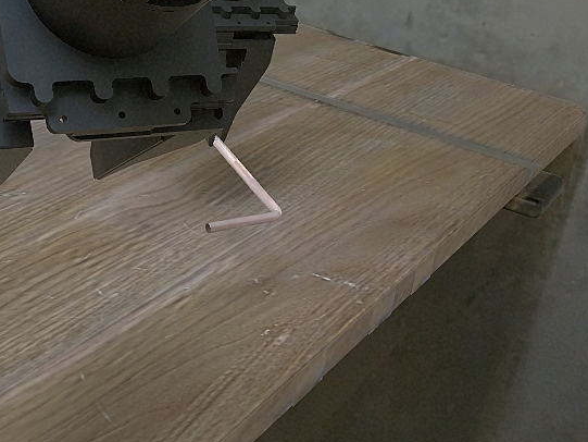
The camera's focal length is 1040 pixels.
<question>Which is farther out, pixel x=511, y=253 or pixel x=133, y=311?
a. pixel x=133, y=311
b. pixel x=511, y=253</question>
<answer>b.</answer>
<question>farther from camera: pixel x=560, y=231 or pixel x=201, y=49?
a. pixel x=201, y=49
b. pixel x=560, y=231</question>
<answer>b.</answer>
<question>Is the camera closer to pixel x=330, y=142 than to pixel x=320, y=32?
a. Yes
b. No</question>
<answer>a.</answer>
<question>Is the separation between pixel x=452, y=186 and the camera under 40 cm?
a. Yes
b. No</question>
<answer>b.</answer>
<question>Distance between pixel x=330, y=142 and pixel x=560, y=231 please
a. 84.2 cm
b. 17.8 cm
c. 38.7 cm
d. 8.2 cm</question>
<answer>c.</answer>
<question>How far does pixel x=511, y=253 sit from pixel x=201, y=49?
a. 163.2 cm
b. 91.3 cm</question>
<answer>b.</answer>
